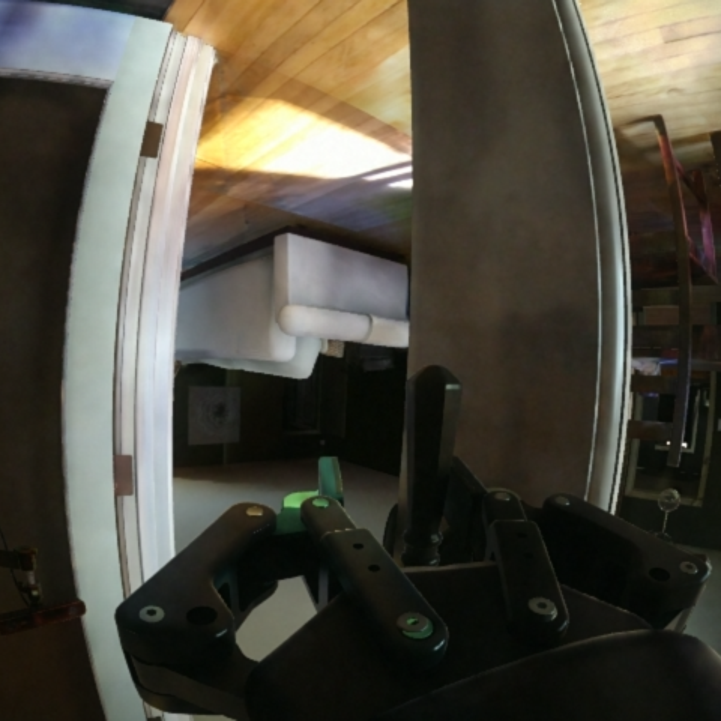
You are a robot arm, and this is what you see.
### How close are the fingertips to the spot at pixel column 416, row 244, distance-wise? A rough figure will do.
0.13 m

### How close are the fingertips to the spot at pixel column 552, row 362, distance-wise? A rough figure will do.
0.08 m

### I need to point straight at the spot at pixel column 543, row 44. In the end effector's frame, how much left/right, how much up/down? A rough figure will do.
0.09 m to the right, 0.21 m up

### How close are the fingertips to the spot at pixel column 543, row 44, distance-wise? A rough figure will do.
0.23 m

